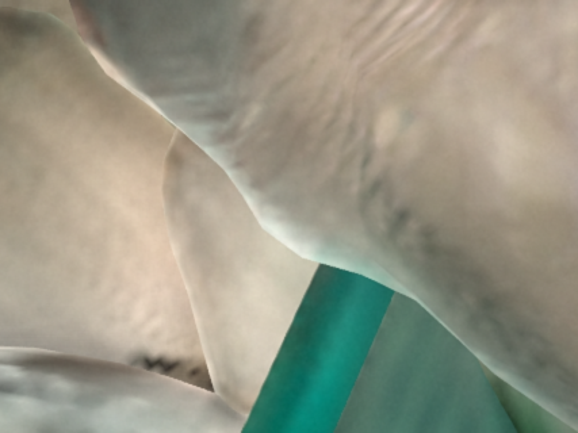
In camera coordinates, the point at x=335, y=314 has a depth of 52.5 centimetres.
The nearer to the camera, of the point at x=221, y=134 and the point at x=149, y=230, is the point at x=221, y=134.
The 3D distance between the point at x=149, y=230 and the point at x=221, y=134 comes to 20.7 centimetres.
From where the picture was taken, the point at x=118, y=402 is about 60.0 centimetres away.
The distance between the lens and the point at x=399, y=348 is 56.2 centimetres.
